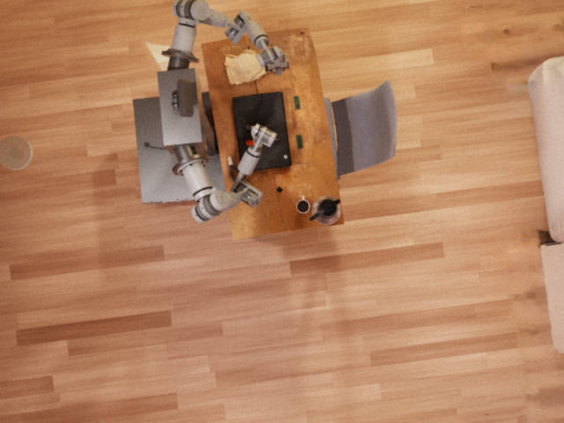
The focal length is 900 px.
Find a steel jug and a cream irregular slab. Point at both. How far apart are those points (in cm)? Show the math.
Steel jug: at (318, 218), depth ≈ 431.2 cm
Cream irregular slab: at (249, 63), depth ≈ 446.9 cm
Gap in the image plane ≈ 83.9 cm
Depth gap = 446.9 - 431.2 = 15.7 cm
Total distance = sqrt(gap in the image plane^2 + depth gap^2) = sqrt(83.9^2 + 15.7^2) = 85.4 cm
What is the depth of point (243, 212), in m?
4.458
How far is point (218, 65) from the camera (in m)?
4.516
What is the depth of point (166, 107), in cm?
379.6
